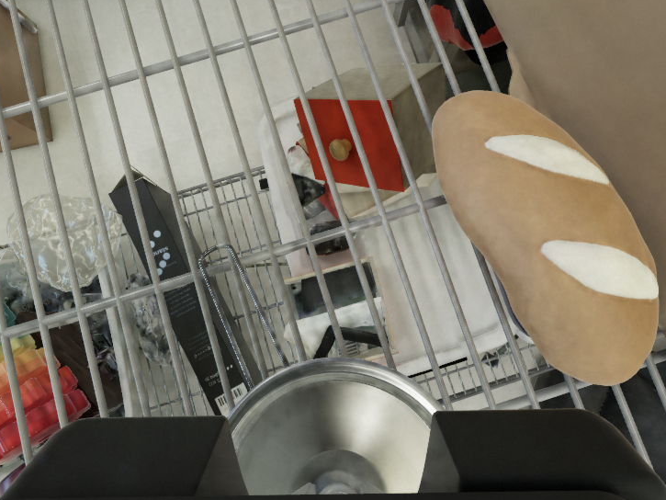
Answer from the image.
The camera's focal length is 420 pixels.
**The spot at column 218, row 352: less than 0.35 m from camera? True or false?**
true

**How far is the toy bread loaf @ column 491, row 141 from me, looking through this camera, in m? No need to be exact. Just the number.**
0.17

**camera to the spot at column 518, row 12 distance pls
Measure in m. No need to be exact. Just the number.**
0.22

